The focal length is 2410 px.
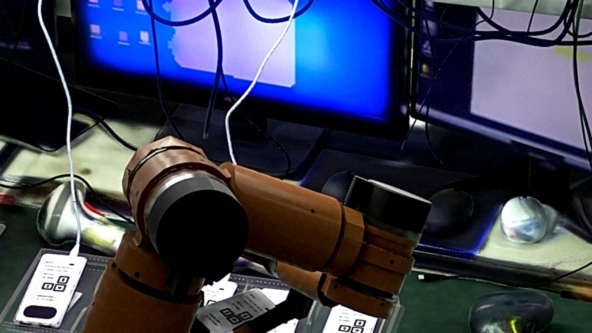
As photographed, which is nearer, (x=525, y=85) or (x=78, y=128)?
(x=525, y=85)

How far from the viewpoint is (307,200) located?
260.2cm

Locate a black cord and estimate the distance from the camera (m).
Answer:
(289, 165), 3.248 m

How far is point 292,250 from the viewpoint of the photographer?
8.519 ft

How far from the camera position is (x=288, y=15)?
10.646ft

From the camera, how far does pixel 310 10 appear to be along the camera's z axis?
323.0cm

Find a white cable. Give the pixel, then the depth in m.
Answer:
(269,53), 3.124 m

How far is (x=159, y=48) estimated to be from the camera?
3.343 meters

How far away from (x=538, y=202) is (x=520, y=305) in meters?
0.238

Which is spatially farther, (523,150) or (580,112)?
(523,150)

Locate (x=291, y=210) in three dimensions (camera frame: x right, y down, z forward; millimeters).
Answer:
(-5, 47, 2585)

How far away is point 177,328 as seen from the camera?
250.7 centimetres

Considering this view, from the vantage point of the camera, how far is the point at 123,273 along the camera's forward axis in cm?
250.7

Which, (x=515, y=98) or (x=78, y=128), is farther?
(x=78, y=128)

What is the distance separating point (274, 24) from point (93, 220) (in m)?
0.361

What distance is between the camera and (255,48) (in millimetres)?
3291

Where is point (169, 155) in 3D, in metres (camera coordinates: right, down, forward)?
(-0.133, -0.012, 2.516)

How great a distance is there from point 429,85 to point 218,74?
1.005 ft

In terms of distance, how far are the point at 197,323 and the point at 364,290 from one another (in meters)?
0.354
